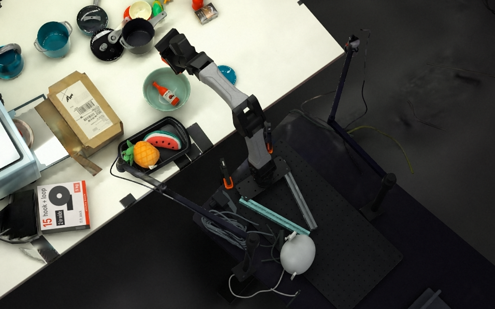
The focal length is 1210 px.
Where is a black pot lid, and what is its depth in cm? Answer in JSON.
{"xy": [106, 37], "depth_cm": 437.0}
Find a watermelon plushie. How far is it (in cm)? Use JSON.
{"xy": [165, 137], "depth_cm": 424.5}
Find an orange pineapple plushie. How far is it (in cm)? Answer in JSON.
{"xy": [143, 157], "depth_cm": 418.4}
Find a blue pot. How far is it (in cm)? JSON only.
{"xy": [49, 43], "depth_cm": 439.0}
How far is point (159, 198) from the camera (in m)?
5.025
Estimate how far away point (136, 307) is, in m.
4.869
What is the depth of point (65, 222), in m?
4.117
